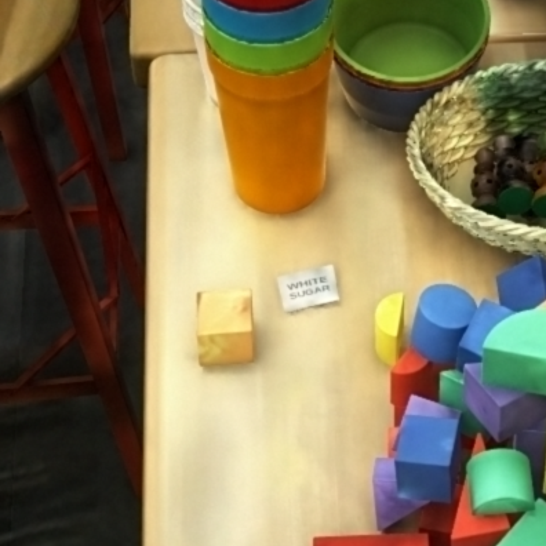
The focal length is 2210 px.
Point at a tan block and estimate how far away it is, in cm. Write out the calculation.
Location: (221, 306)
Opposite edges: (222, 289), (226, 363)
Span in the image = sqrt((226 - 222)**2 + (363 - 289)**2) = 74 px
Physical span ~ 5.0 cm
Depth = focal length * physical span / span in the image = 2210 * 5.0 / 74 = 149.3 cm
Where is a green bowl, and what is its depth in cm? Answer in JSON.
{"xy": [448, 11], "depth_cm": 168.1}
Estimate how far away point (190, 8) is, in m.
1.580
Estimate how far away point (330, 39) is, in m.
1.520
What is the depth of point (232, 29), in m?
1.448
